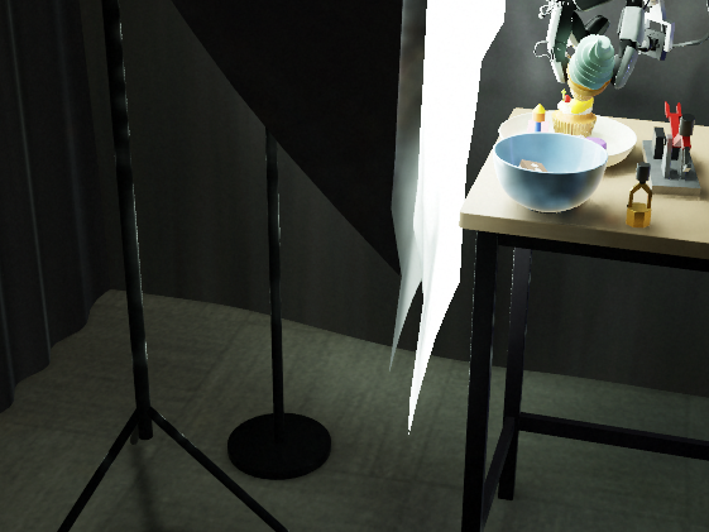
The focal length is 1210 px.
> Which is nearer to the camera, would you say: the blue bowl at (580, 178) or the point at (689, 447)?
the blue bowl at (580, 178)
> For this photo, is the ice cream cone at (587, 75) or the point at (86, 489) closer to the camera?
the ice cream cone at (587, 75)
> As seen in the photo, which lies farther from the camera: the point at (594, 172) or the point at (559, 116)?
the point at (559, 116)
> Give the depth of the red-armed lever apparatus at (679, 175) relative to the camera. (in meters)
roughly 1.64m
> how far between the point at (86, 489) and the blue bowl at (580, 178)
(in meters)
roughly 0.98m
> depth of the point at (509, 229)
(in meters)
roughly 1.55m
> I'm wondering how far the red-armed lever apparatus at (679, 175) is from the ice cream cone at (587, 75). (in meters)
roughly 0.26m
